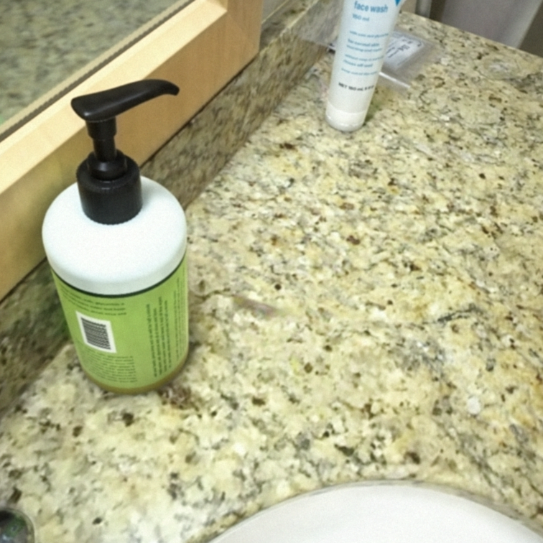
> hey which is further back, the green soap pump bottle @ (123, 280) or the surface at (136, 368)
the surface at (136, 368)
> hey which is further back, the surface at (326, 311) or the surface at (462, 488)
the surface at (326, 311)
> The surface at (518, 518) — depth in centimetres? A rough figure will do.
33 centimetres
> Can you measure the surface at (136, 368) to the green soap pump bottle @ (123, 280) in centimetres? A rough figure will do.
8 centimetres
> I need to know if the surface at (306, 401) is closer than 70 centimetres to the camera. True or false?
true
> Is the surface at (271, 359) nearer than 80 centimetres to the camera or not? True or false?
true
